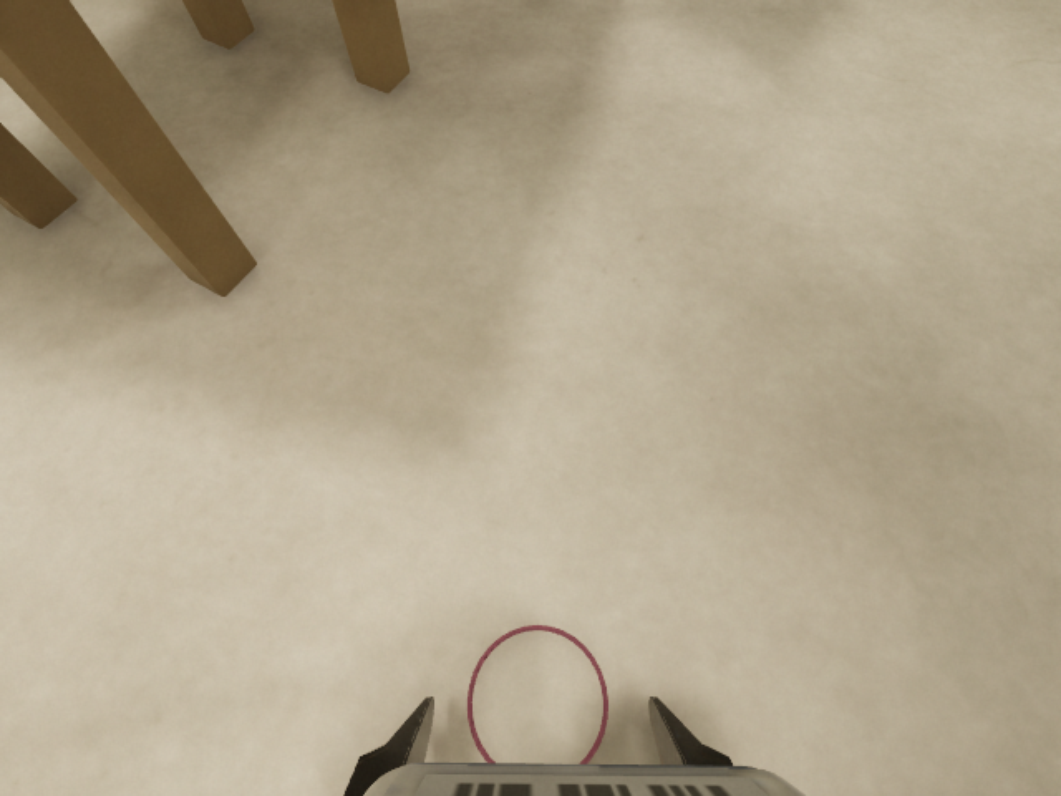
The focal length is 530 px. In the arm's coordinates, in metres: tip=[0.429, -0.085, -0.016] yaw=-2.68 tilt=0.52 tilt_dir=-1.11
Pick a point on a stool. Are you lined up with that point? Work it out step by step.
Stool: pixel (78, 87)
Going straight down, the gripper lands at: (540, 694)
Gap right in the image ≈ -0.143 m
Gap up in the image ≈ 0.171 m
Image right, in the arm's axes = (cos(yaw), sin(yaw)) = (cos(-2.68), sin(-2.68)) = (-0.895, -0.445)
Image up, in the arm's axes = (-sin(yaw), cos(yaw)) = (0.445, -0.895)
Move = gap right · image right + gap up · image up = -0.143 · (-0.895, -0.445) + 0.171 · (0.445, -0.895) = (0.204, -0.089) m
New position = tip + move = (0.429, -0.085) + (0.204, -0.089) = (0.633, -0.174) m
Length of the move = √(0.204² + (-0.089)²) = 0.223 m
Lined up (within 0.02 m)? 0.223 ≥ 0.02, so no
